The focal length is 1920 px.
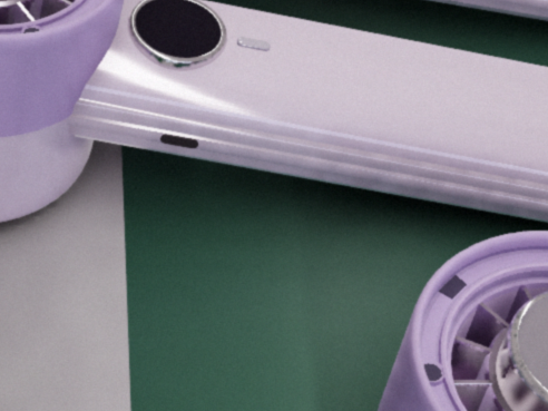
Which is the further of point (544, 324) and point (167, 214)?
point (167, 214)

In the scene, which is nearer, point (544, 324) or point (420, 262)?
point (544, 324)

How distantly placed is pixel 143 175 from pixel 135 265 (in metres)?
0.028

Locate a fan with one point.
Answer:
(72, 49)

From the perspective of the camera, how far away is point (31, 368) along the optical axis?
0.406m

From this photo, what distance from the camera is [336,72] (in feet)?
1.387

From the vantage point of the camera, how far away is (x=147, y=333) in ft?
1.371

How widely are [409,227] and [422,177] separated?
0.067ft

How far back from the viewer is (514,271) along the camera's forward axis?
352 millimetres

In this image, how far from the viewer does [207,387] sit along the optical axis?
1.340 feet

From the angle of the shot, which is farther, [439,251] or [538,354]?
[439,251]

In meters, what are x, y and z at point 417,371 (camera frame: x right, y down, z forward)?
(0.025, 0.028, 0.328)

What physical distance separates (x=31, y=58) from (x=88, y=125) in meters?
0.029

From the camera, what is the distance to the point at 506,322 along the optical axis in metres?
0.347

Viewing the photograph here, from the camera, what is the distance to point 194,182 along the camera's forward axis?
0.448m

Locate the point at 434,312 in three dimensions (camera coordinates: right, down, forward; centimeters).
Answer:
(2.9, 1.9, 34.3)

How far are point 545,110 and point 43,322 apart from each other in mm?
121

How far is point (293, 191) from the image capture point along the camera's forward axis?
44.7 centimetres
